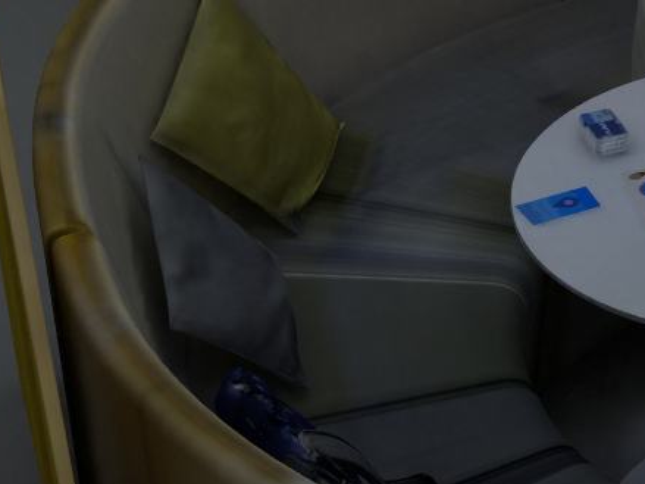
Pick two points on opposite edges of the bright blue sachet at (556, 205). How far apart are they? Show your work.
Physical span ≈ 11.9 cm
Edges: (524, 215), (593, 195)
Span in pixels = √((593 − 524)² + (215 − 195)²) = 72 px
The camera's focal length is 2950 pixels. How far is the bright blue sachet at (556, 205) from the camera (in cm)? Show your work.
Distance from the camera = focal length × physical span ÷ span in pixels = 2950 × 11.9 ÷ 72 = 487.6 cm
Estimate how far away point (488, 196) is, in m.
5.173
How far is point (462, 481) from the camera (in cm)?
453.0
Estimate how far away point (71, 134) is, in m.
4.686
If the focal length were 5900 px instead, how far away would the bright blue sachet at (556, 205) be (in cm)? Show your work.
Distance from the camera = focal length × physical span ÷ span in pixels = 5900 × 11.9 ÷ 72 = 975.1 cm
